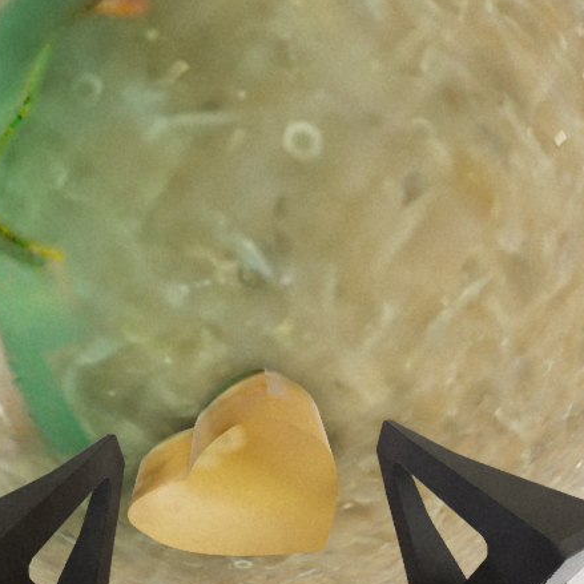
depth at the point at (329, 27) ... 8.2 cm
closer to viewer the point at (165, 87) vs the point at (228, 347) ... the point at (165, 87)
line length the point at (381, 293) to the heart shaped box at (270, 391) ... 4.6 cm
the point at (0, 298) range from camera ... 9.1 cm
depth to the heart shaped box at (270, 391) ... 10.0 cm
